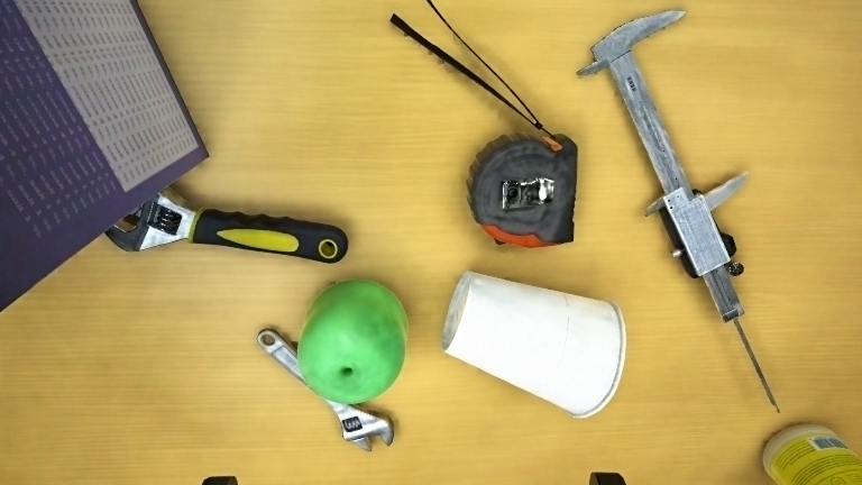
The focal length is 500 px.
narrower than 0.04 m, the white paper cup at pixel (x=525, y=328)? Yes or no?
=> No
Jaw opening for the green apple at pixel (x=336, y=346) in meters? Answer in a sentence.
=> It's about 0.072 m across.
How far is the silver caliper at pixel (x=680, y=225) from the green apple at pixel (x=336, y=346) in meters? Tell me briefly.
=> roughly 0.255 m
